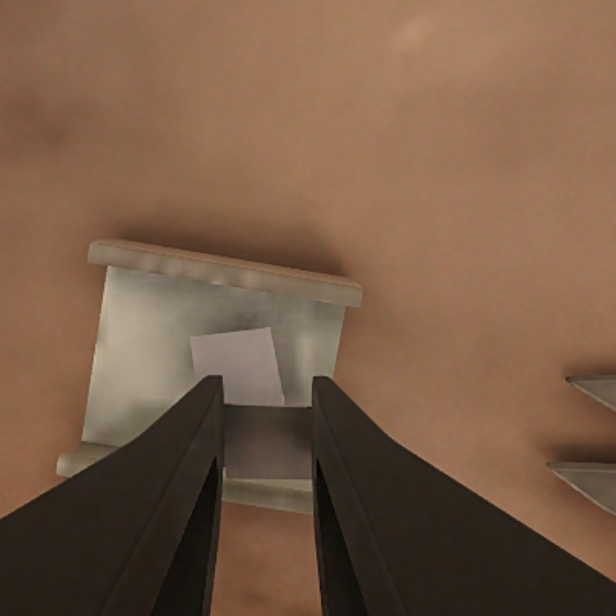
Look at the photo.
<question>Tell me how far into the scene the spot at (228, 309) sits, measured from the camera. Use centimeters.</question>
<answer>about 15.3 centimeters</answer>
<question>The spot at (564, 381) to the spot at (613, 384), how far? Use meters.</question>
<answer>about 0.011 meters</answer>
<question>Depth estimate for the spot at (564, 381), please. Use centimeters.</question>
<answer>about 16.2 centimeters</answer>
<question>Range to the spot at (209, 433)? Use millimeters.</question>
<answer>about 95 millimeters</answer>
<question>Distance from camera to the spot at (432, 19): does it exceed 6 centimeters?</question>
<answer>yes</answer>
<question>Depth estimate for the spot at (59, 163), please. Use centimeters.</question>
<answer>about 14.5 centimeters</answer>
